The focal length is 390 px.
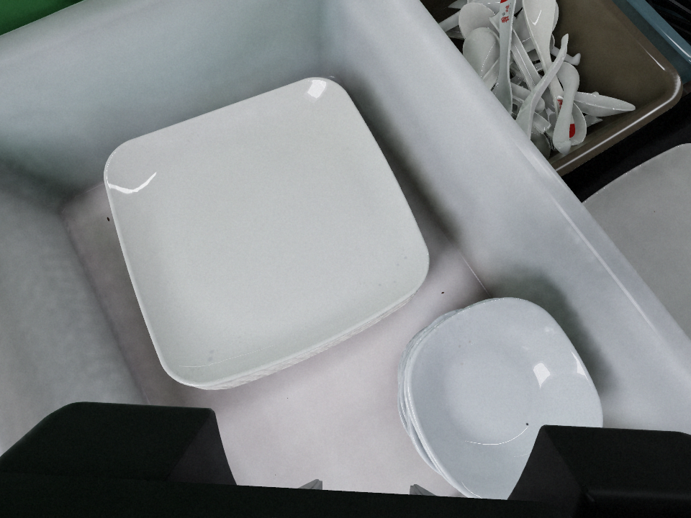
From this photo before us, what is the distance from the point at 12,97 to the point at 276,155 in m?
0.204

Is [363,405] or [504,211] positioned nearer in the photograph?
[504,211]

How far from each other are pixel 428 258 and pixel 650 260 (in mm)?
255

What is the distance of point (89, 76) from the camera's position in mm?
338

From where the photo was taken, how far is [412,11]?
0.995 ft

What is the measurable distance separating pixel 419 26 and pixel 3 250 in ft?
1.203

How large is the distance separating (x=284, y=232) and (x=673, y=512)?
1.088ft

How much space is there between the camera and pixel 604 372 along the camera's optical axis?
0.294 meters

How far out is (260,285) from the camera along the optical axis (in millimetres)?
341

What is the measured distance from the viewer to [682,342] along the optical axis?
9.20 inches

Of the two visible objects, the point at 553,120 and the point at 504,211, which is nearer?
the point at 504,211

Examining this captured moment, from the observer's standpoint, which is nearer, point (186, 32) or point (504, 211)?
point (504, 211)

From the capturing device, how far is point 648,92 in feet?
1.224

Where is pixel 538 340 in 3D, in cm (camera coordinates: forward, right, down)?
(28.2, 14.3, 6.1)

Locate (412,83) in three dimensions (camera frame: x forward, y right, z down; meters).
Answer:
(0.338, 0.059, -0.153)

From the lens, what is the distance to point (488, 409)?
28.4cm

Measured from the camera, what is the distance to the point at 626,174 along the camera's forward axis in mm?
400
